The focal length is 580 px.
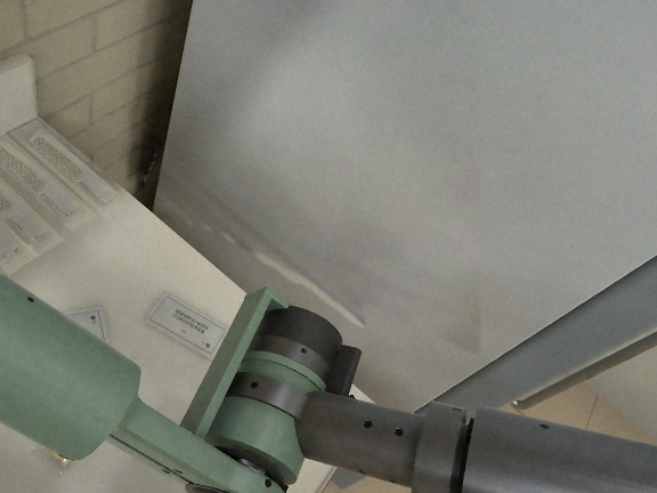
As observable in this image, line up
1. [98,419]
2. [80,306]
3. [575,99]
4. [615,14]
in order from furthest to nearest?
1. [80,306]
2. [575,99]
3. [615,14]
4. [98,419]

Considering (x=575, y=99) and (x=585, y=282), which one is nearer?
(x=575, y=99)

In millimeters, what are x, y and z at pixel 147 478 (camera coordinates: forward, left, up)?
(587, 185, -238)

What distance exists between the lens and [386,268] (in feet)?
2.85

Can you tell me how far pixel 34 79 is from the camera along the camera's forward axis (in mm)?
720

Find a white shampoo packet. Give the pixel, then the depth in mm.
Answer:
[204,329], 689 mm

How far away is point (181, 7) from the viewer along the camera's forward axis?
2.983 feet

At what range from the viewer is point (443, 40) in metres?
0.61

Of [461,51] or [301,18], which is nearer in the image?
[461,51]

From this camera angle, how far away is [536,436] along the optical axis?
32.8 centimetres

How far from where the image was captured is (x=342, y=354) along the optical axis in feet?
1.38

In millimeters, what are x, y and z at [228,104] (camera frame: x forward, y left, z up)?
(850, 148, 210)

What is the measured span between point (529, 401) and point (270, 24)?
70.7 centimetres

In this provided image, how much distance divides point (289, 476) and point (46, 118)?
0.67m

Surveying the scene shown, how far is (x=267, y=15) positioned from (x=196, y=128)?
26.6cm

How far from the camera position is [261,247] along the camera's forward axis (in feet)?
3.33

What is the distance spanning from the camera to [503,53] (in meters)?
0.58

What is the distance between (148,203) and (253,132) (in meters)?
0.57
